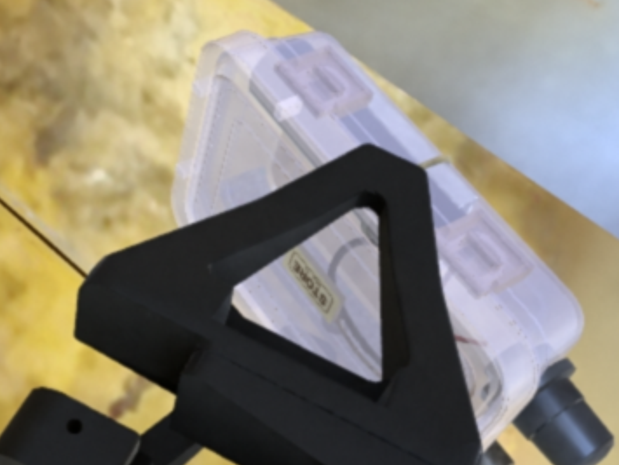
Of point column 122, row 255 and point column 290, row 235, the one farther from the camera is point column 290, row 235.
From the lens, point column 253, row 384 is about 6.1 inches away.
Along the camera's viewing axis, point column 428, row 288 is 7.4 inches out.
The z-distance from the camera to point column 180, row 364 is 6.5 inches.
